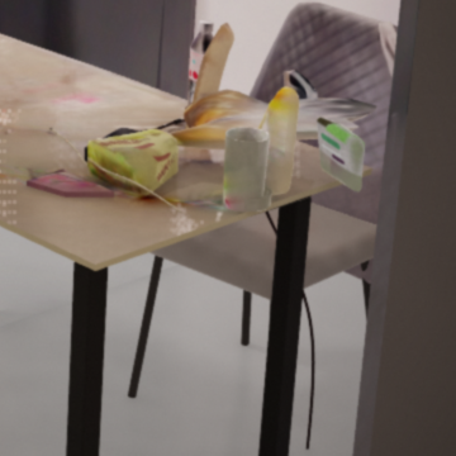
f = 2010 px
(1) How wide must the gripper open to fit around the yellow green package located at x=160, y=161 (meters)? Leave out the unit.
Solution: 0.19
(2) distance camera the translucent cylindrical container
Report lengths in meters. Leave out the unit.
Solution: 4.00
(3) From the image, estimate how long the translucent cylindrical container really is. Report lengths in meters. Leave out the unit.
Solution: 0.17
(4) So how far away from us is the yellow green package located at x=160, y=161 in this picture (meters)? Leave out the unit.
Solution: 4.13
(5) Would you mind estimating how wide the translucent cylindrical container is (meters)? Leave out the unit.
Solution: 0.08
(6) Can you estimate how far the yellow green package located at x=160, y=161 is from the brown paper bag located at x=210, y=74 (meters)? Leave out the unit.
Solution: 0.32
